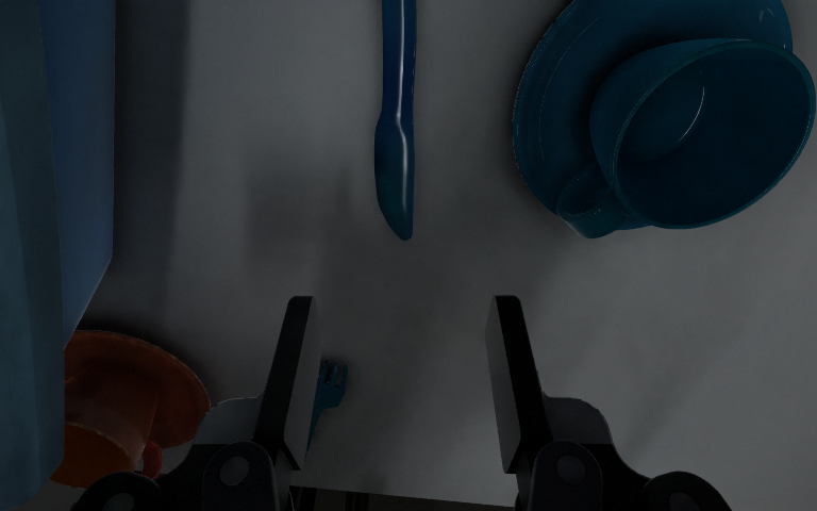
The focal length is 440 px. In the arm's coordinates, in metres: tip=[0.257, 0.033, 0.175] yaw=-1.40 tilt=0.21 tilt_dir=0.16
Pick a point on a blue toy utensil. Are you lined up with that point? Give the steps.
Blue toy utensil: at (394, 126)
Where the gripper would land: (405, 190)
Offset right in the image ≈ -0.004 m
Offset up in the image ≈ 0.028 m
Image right, in the arm's axes = (cos(yaw), sin(yaw)) = (cos(-1.40), sin(-1.40)) = (0.170, -0.985)
Image up, in the arm's axes = (-sin(yaw), cos(yaw)) = (0.985, 0.170)
Move = offset right * image right + offset up * image up = -0.004 * (0.170, -0.985) + 0.028 * (0.985, 0.170) = (0.027, 0.009) m
New position = tip + move = (0.257, 0.033) + (0.027, 0.009) = (0.284, 0.042) m
Distance to move = sqrt(0.027^2 + 0.009^2) = 0.028 m
Lined up (within 0.02 m)? 0.028 >= 0.02, so no
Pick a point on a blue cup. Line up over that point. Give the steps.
Blue cup: at (656, 109)
Where the gripper would land: (405, 190)
Offset right in the image ≈ 0.095 m
Offset up in the image ≈ 0.035 m
Image right, in the arm's axes = (cos(yaw), sin(yaw)) = (cos(-1.40), sin(-1.40)) = (0.170, -0.985)
Image up, in the arm's axes = (-sin(yaw), cos(yaw)) = (0.985, 0.170)
Move = offset right * image right + offset up * image up = 0.095 * (0.170, -0.985) + 0.035 * (0.985, 0.170) = (0.051, -0.088) m
New position = tip + move = (0.257, 0.033) + (0.051, -0.088) = (0.308, -0.055) m
Distance to move = sqrt(0.051^2 + (-0.088)^2) = 0.102 m
Lined up to begin with (within 0.02 m)? 0.102 >= 0.02, so no
